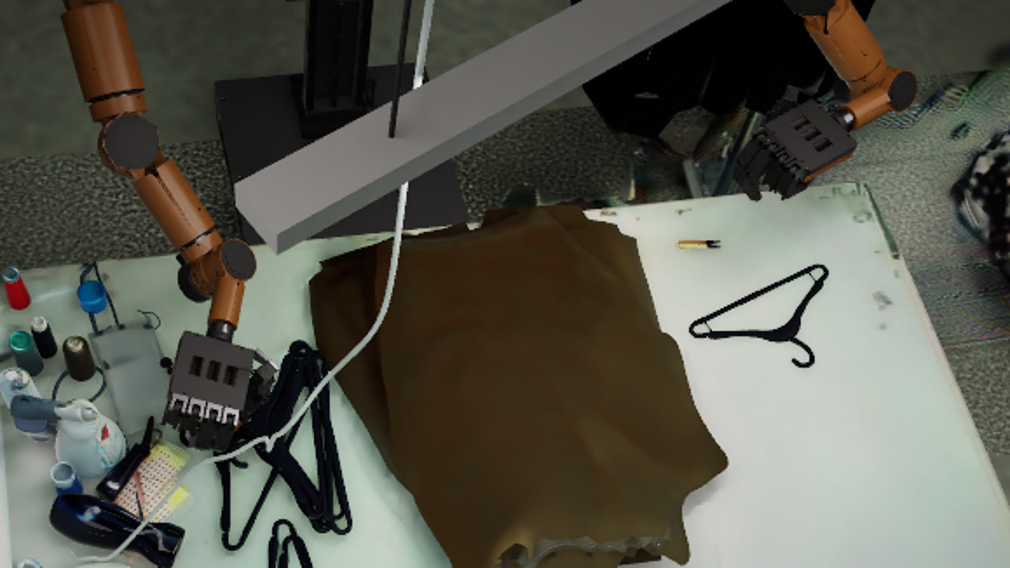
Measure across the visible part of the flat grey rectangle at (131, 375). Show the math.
Actual size ≈ 10.6 cm
Opposite edges: (106, 385), (161, 365)
Size in pixels = √((161 - 106)² + (385 - 365)²) = 59 px
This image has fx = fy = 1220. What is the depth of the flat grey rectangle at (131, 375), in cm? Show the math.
Depth = focal length · actual size / size in pixels = 1220 · 10.6 / 59 = 219.2 cm
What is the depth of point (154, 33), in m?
3.552
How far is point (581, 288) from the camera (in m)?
2.393
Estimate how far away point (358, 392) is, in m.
2.274
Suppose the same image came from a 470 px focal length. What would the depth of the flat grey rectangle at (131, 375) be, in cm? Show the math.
Depth = focal length · actual size / size in pixels = 470 · 10.6 / 59 = 84.4 cm
